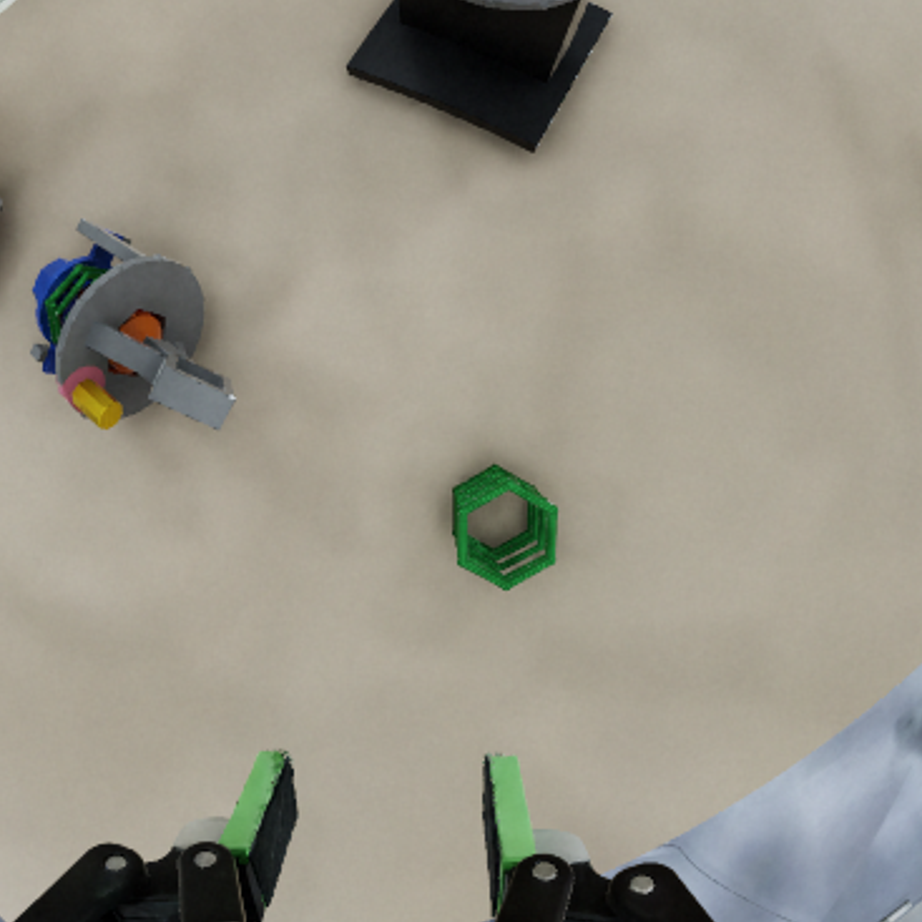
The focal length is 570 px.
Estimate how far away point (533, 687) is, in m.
0.24
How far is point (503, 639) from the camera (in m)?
0.23
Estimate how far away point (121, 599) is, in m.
0.23
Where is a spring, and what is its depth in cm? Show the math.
Location: (548, 536)
Edge pixels: (504, 469), (504, 589)
Size in pixels = 589 - 469 = 120 px
Real size ≈ 4.0 cm
Distance = focal length * real size / size in pixels = 570 * 4.0 / 120 = 19.0 cm
